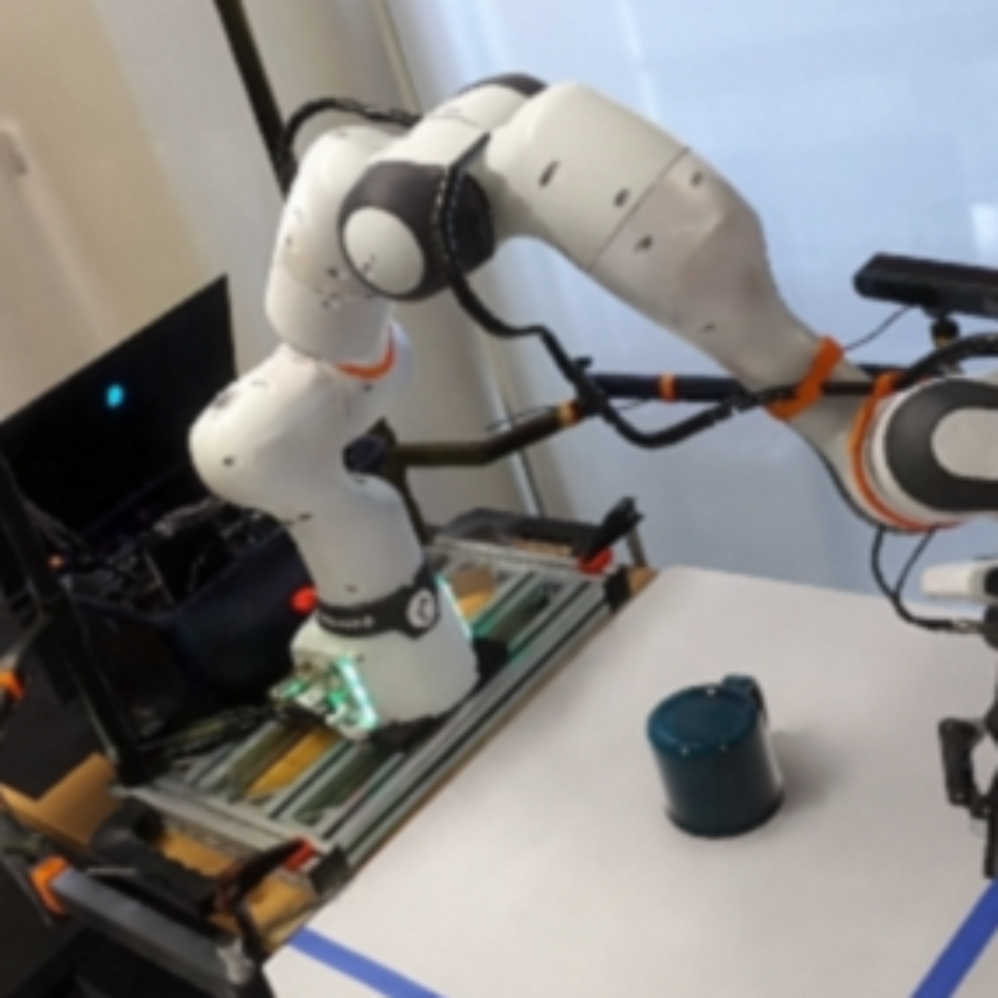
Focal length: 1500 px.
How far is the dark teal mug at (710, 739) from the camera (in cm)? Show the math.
Actual span ≈ 12.9 cm
Endpoints: (697, 686), (734, 836)
Span in the image = √((734 - 697)² + (836 - 686)²) = 154 px
Depth = focal length · actual span / span in the image = 1500 · 12.9 / 154 = 125.6 cm
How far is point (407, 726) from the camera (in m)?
1.48
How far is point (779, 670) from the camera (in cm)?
143.5
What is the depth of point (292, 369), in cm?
135.5
